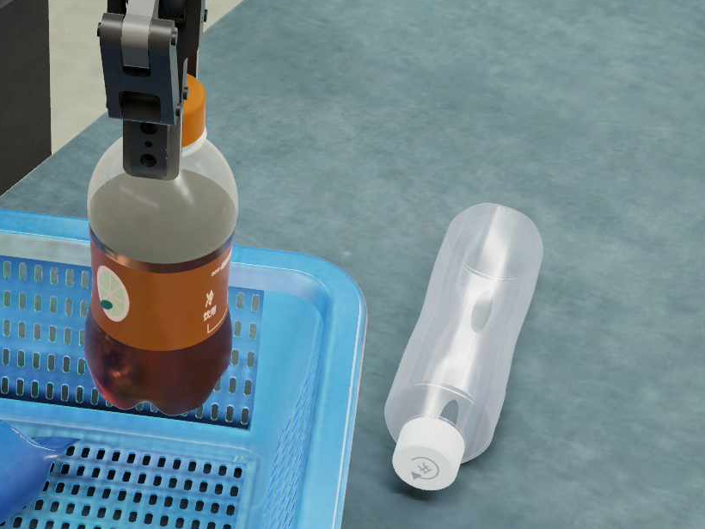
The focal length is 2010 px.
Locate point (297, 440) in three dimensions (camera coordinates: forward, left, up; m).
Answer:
(0.899, 0.024, -0.079)

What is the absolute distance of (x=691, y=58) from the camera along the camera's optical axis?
1.264 meters

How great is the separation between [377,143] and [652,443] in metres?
0.266

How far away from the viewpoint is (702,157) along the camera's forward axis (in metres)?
1.189

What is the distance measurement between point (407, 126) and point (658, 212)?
0.514 ft

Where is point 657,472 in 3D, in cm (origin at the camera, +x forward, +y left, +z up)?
(99.6, -15.1, -10.3)

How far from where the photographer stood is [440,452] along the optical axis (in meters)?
0.940

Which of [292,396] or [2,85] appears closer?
[292,396]

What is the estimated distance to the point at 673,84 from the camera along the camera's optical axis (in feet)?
4.073

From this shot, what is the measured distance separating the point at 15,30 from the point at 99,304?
0.480 m

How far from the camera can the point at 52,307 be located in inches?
41.21

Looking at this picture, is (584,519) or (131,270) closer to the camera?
(131,270)

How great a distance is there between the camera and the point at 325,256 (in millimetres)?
1095

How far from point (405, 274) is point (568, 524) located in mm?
188

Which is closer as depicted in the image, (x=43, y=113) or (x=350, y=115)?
(x=350, y=115)

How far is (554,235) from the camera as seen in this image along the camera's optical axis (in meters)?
1.125

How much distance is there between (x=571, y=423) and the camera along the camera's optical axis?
3.333 feet
